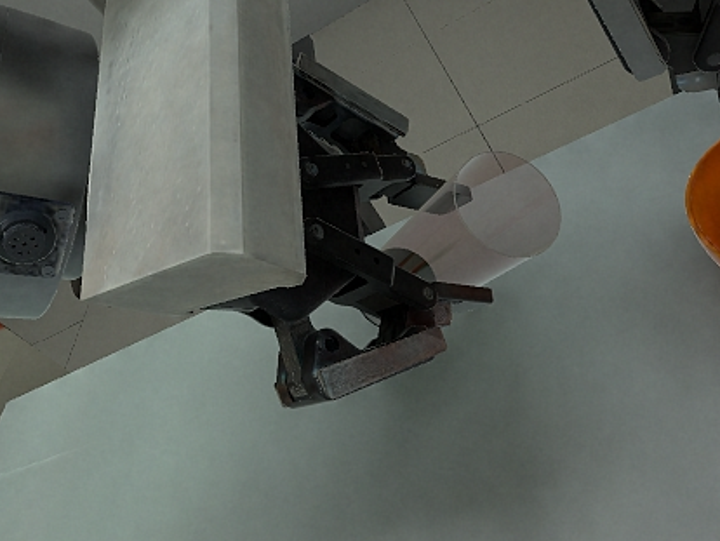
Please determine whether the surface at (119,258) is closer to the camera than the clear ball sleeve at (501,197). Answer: yes
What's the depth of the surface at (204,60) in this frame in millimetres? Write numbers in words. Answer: eighty-eight millimetres
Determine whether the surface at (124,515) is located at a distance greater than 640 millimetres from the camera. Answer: no
